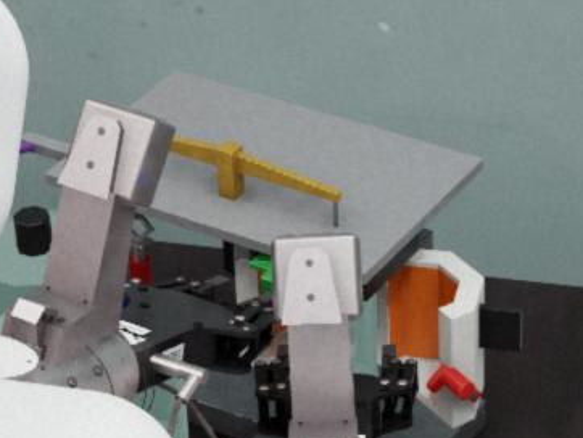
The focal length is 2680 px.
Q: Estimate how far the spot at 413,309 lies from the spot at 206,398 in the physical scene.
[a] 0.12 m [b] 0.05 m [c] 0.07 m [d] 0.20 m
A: [d]
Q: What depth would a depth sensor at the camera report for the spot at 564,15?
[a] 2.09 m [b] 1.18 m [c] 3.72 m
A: [a]
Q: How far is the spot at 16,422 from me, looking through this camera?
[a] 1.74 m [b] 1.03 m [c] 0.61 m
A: [b]
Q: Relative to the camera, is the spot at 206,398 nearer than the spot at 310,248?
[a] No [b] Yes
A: [a]
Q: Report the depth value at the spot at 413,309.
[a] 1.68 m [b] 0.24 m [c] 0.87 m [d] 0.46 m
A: [a]
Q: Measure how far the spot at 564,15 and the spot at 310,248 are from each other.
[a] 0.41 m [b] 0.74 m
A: [b]
